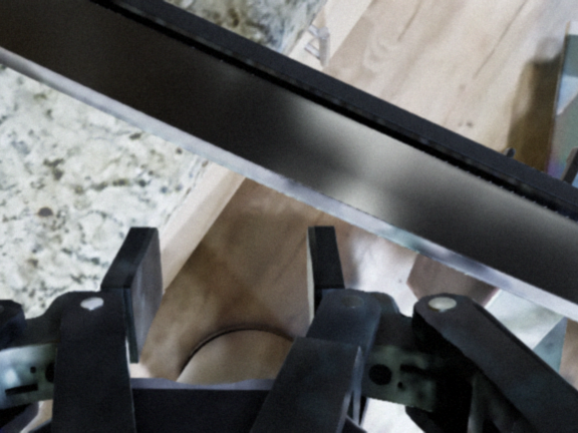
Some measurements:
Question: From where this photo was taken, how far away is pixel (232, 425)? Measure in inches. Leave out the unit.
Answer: 4.4

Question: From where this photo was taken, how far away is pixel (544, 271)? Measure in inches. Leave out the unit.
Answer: 8.4

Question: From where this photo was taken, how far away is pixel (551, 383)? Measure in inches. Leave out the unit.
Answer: 4.7

